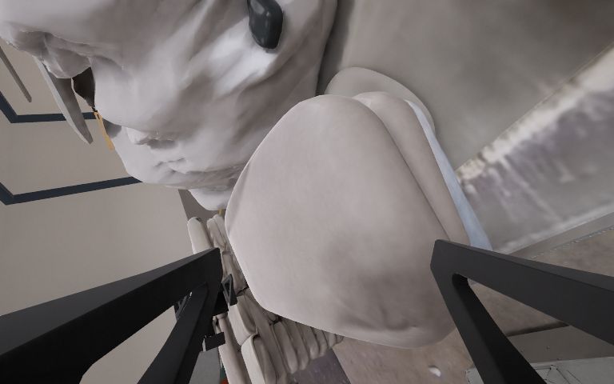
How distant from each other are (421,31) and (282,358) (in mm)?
1209

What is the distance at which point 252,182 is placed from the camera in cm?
27.3

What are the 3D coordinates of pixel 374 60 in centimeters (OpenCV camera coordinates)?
(8.9, -17.2, 31.6)

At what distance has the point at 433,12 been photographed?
0.246 m

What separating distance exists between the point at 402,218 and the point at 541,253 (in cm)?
16.5

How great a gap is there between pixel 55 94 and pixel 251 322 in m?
1.029

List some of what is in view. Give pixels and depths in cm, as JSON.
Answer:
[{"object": "cushion", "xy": [344, 204], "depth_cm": 16.8}]

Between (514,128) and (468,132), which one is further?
(468,132)

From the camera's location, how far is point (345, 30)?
0.344m

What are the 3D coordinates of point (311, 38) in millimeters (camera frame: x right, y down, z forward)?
(6, -216, 341)

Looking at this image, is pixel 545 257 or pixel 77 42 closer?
pixel 77 42

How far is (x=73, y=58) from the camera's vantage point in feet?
0.825

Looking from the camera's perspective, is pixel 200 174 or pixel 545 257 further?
pixel 545 257

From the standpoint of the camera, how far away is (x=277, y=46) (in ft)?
0.919

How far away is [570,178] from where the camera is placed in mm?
192

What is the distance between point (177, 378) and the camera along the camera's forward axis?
0.069 metres

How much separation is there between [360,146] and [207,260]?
12.0 cm

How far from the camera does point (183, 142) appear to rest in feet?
1.098
